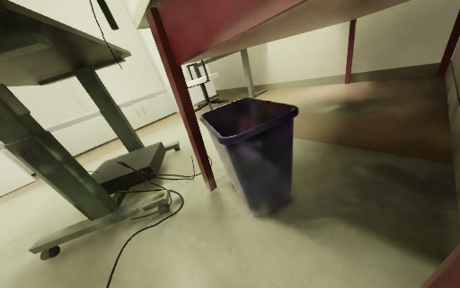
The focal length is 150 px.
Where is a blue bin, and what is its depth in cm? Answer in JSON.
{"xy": [257, 145], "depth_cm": 39.9}
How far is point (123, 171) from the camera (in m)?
0.852
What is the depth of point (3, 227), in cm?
101.4
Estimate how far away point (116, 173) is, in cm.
85.8
